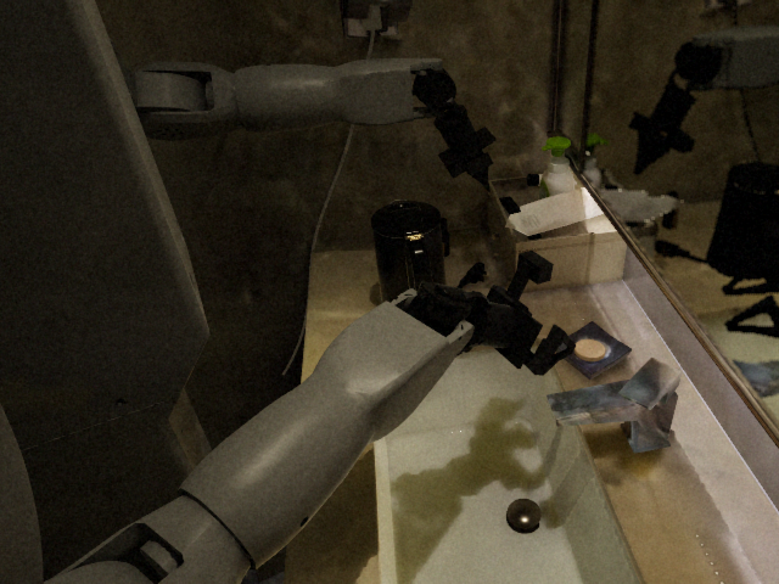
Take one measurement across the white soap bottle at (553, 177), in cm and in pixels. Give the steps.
Physical size ≈ 6.7 cm
Edges: (549, 158), (557, 194)
Size in pixels = √((557 − 549)² + (194 − 158)²) = 37 px
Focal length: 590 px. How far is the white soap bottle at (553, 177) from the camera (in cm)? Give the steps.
Distance = focal length × physical size / size in pixels = 590 × 6.7 / 37 = 106.8 cm
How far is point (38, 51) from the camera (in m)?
0.36
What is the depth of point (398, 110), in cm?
97.8
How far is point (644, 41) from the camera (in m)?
0.73
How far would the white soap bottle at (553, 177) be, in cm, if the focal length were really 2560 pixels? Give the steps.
Distance = focal length × physical size / size in pixels = 2560 × 6.7 / 37 = 463.6 cm
